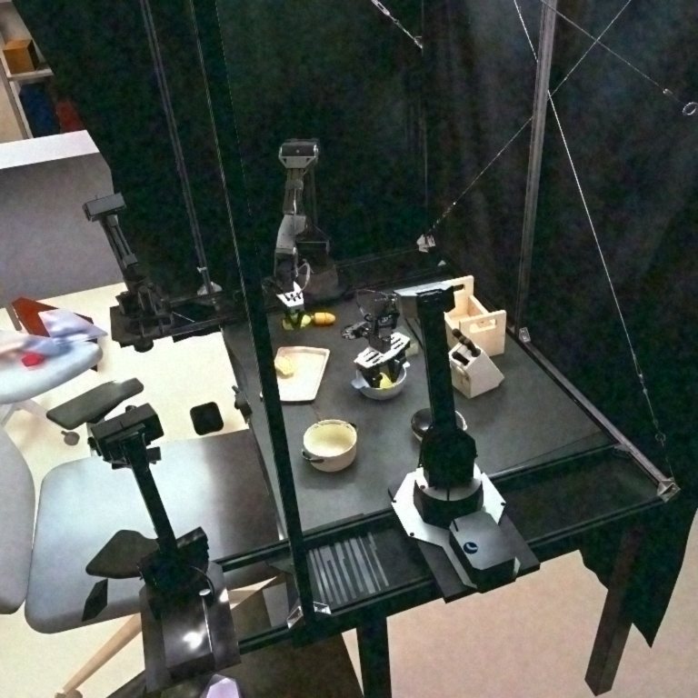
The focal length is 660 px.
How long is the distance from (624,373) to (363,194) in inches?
40.00

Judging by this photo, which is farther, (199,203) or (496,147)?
(199,203)

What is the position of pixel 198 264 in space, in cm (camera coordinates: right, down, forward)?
(-46.4, -25.9, 203.4)

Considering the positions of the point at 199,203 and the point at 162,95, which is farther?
the point at 199,203

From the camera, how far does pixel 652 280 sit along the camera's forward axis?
123.3cm

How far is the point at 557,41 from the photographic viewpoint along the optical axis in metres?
1.328

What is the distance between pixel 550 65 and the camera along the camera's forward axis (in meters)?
1.357

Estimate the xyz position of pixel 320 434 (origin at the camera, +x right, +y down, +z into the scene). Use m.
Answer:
(-0.065, 0.194, 1.488)

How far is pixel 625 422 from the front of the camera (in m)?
1.420

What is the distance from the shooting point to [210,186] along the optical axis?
1.893m

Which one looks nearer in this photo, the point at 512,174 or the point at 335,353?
the point at 512,174

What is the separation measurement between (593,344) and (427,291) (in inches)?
21.04

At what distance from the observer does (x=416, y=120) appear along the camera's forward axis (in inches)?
78.36

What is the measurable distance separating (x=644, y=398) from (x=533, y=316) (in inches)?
16.33

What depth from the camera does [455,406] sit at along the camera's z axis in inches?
61.80

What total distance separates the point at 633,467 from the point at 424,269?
3.057ft

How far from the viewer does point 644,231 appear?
1.220m

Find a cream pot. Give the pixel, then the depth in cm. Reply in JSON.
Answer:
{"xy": [334, 439], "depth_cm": 150.0}
